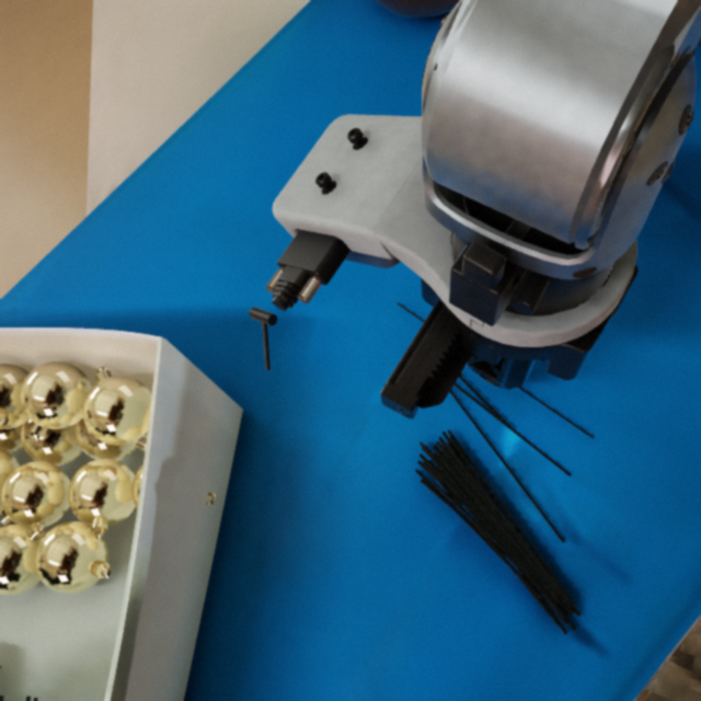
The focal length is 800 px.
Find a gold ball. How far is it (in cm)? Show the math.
Position in the image: (117, 405)
Opposite edges: (105, 442), (131, 376)
Size in pixels = √((131 − 105)² + (442 − 376)²) = 71 px
Physical size ≈ 3.1 cm
Distance = focal length × physical size ÷ size in pixels = 800 × 3.1 ÷ 71 = 34.9 cm
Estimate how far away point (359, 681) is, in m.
0.31
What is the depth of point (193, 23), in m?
0.58
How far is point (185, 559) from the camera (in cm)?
33.1
